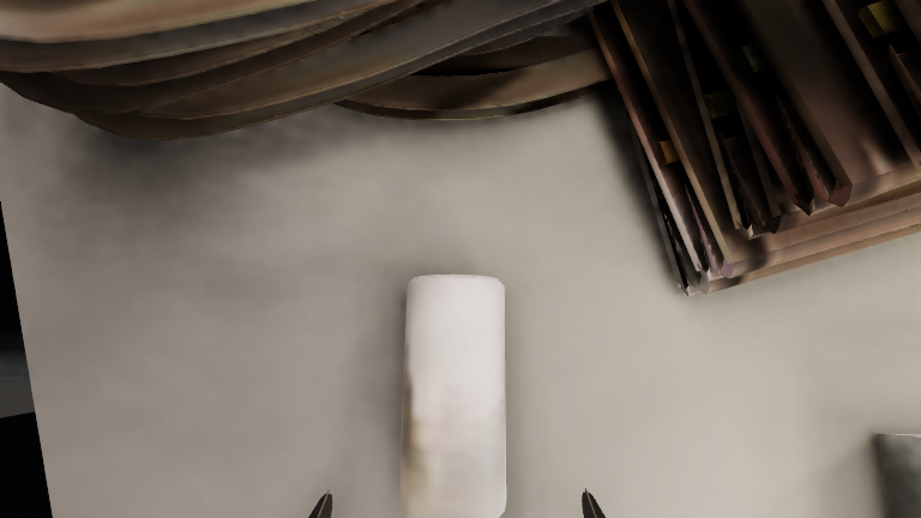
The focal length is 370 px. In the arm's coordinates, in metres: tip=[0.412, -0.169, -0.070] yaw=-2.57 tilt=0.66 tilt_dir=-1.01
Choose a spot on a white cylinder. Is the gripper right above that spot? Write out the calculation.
White cylinder: at (457, 371)
Spot straight below the gripper: (455, 476)
Gap right in the image: about 0.000 m
Gap up in the image: about 0.030 m
Image right, in the arm's axes = (cos(yaw), sin(yaw)) = (cos(-2.57), sin(-2.57)) = (-0.841, -0.541)
Image up, in the arm's axes = (-sin(yaw), cos(yaw)) = (0.541, -0.841)
Move = gap right * image right + gap up * image up = 0.000 * (-0.841, -0.541) + 0.030 * (0.541, -0.841) = (0.016, -0.025) m
Target = tip + move = (0.412, -0.169) + (0.016, -0.025) = (0.428, -0.194) m
Length of the move = sqrt(0.016^2 + (-0.025)^2) = 0.030 m
Lined up (within 0.02 m)? 0.030 >= 0.02, so no
